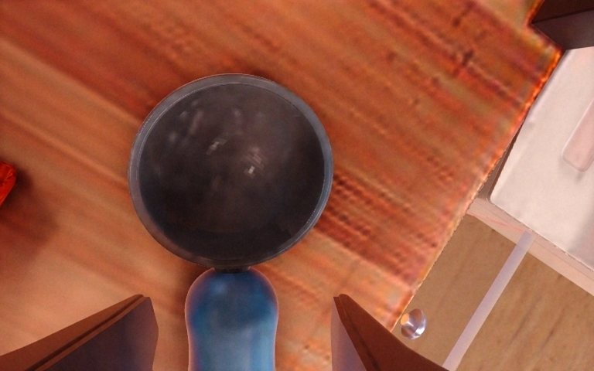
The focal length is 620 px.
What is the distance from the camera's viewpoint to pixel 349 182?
0.443ft

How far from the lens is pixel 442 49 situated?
136mm

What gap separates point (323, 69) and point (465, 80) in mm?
33

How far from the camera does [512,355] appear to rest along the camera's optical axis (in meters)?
0.290

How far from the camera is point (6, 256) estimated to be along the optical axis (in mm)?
122

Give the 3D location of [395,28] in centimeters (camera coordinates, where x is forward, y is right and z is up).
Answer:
(13.3, 2.1, 3.4)

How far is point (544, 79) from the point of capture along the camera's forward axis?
142 millimetres

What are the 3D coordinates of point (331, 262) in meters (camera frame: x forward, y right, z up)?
(0.137, 0.008, -0.017)

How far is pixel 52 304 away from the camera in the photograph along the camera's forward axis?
0.125 metres

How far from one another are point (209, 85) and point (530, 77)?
7.7 centimetres

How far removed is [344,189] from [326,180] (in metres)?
0.020

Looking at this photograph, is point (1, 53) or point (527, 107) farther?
point (527, 107)

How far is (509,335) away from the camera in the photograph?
28.8cm

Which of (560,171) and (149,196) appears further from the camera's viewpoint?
(560,171)

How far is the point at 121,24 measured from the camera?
0.121 meters

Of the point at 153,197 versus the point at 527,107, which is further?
the point at 527,107

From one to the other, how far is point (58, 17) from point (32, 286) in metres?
0.053

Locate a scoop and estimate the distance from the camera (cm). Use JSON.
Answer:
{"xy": [228, 145], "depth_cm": 12.6}
